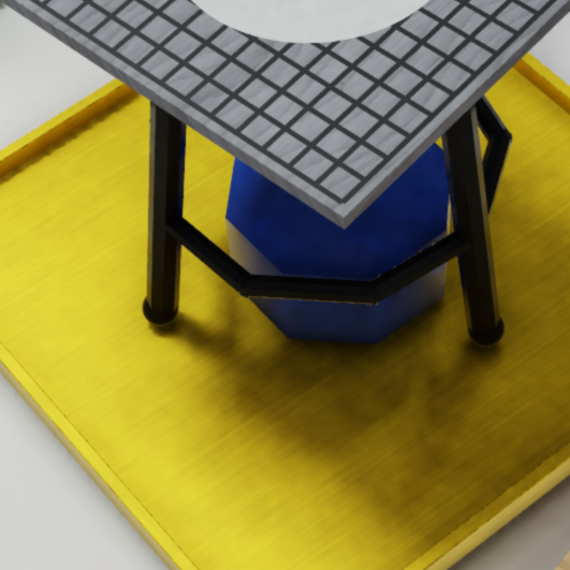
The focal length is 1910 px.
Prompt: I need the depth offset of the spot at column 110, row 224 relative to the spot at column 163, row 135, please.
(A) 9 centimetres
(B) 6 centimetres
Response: A

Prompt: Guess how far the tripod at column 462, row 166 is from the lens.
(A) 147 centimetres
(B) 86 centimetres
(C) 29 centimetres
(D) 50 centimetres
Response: D

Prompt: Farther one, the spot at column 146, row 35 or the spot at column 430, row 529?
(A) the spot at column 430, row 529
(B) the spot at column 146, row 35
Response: A

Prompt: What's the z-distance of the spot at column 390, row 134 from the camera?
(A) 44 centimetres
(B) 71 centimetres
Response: A

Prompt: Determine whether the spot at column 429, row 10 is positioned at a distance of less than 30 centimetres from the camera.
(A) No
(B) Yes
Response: A

